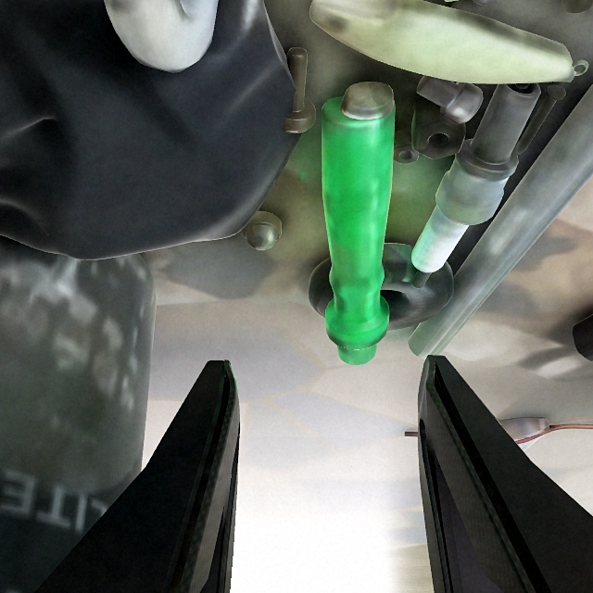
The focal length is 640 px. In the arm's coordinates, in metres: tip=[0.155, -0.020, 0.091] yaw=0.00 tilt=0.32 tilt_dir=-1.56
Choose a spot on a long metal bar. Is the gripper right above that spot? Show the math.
Long metal bar: at (574, 155)
Going straight down, the gripper lands at: (324, 188)
Error right in the picture ≈ 0.055 m
Error up in the picture ≈ 0.010 m
Picture right, in the arm's axes = (cos(yaw), sin(yaw)) = (cos(0.00), sin(0.00)) = (1.000, 0.000)
Picture up, in the arm's axes = (-sin(yaw), cos(yaw)) = (0.000, 1.000)
Move = error right × picture right + error up × picture up = 0.055 × (1.000, 0.000) + 0.010 × (0.000, 1.000) = (0.055, 0.010) m
Goal = tip + move = (0.155, -0.020) + (0.055, 0.010) = (0.210, -0.010) m
Distance to move = √(0.055² + 0.010²) = 0.056 m
Lined up (within 0.02 m)? 0.056 ≥ 0.02, so no
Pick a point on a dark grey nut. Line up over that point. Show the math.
Dark grey nut: at (425, 129)
Going straight down, the gripper lands at: (324, 188)
Error right in the picture ≈ 0.021 m
Error up in the picture ≈ 0.016 m
Picture right, in the arm's axes = (cos(yaw), sin(yaw)) = (cos(0.00), sin(0.00)) = (1.000, 0.000)
Picture up, in the arm's axes = (-sin(yaw), cos(yaw)) = (0.000, 1.000)
Move = error right × picture right + error up × picture up = 0.021 × (1.000, 0.000) + 0.016 × (0.000, 1.000) = (0.021, 0.016) m
Goal = tip + move = (0.155, -0.020) + (0.021, 0.016) = (0.176, -0.004) m
Distance to move = √(0.021² + 0.016²) = 0.026 m
Already lined up (within 0.02 m)? 0.026 ≥ 0.02, so no
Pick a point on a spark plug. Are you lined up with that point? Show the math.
Spark plug: at (468, 204)
Going straight down, the gripper lands at: (324, 188)
Error right in the picture ≈ 0.034 m
Error up in the picture ≈ -0.002 m
Picture right, in the arm's axes = (cos(yaw), sin(yaw)) = (cos(0.00), sin(0.00)) = (1.000, 0.000)
Picture up, in the arm's axes = (-sin(yaw), cos(yaw)) = (0.000, 1.000)
Move = error right × picture right + error up × picture up = 0.034 × (1.000, 0.000) + (-0.002) × (0.000, 1.000) = (0.034, -0.002) m
Goal = tip + move = (0.155, -0.020) + (0.034, -0.002) = (0.189, -0.022) m
Distance to move = √(0.034² + (-0.002)²) = 0.034 m
Lined up (within 0.02 m)? 0.034 ≥ 0.02, so no
